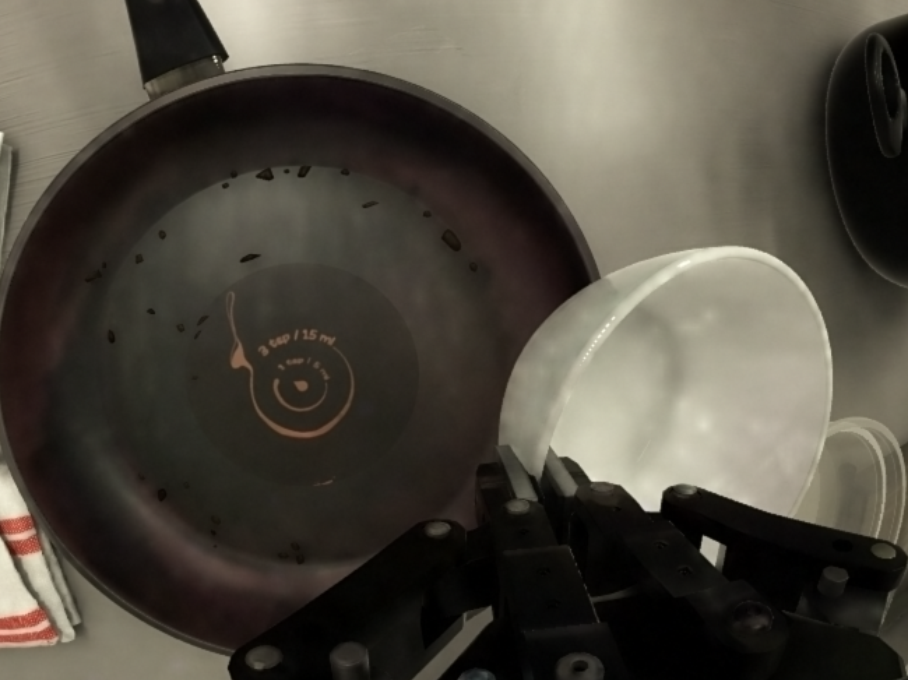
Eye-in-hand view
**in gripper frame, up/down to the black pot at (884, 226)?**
Approximately 0.088 meters up.

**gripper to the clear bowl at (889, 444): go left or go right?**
Looks like right.

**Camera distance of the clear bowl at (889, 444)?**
Close to 0.316 meters.

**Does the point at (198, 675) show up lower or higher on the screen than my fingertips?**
In the photo, the point at (198, 675) appears lower than the fingertips.

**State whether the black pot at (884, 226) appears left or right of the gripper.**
Should be right.

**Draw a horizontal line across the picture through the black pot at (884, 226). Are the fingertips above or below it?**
In the picture, the fingertips are below the black pot at (884, 226).

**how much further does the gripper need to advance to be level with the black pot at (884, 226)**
About 0.159 meters along the axis.

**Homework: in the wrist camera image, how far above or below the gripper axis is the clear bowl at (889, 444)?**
Should be 0.083 meters down.

